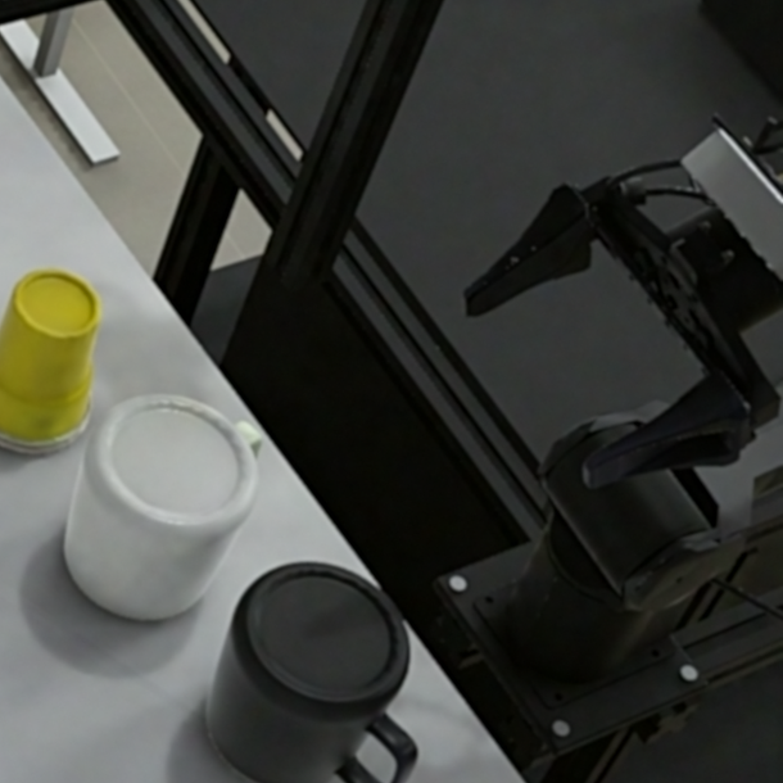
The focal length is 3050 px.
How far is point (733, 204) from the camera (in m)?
1.380
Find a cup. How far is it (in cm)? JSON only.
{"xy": [299, 653], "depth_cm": 153.7}
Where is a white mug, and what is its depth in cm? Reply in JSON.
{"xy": [191, 466], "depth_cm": 159.8}
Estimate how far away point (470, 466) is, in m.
1.859
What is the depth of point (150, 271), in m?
2.818
